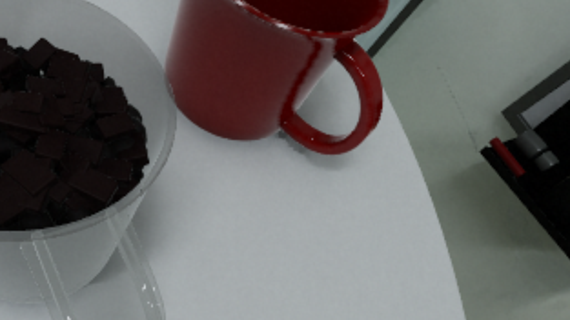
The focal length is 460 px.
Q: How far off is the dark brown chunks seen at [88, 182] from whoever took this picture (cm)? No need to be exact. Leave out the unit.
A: 12
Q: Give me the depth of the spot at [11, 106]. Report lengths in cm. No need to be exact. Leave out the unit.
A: 12
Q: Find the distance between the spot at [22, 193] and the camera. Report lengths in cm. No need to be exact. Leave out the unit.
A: 11
